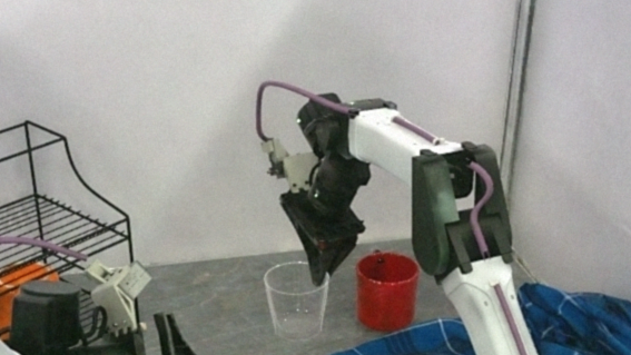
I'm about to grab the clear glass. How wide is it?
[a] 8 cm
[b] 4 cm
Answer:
[a] 8 cm
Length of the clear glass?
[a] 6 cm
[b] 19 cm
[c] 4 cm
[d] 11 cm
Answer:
[d] 11 cm
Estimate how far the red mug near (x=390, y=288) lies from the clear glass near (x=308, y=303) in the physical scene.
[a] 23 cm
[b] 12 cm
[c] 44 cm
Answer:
[b] 12 cm
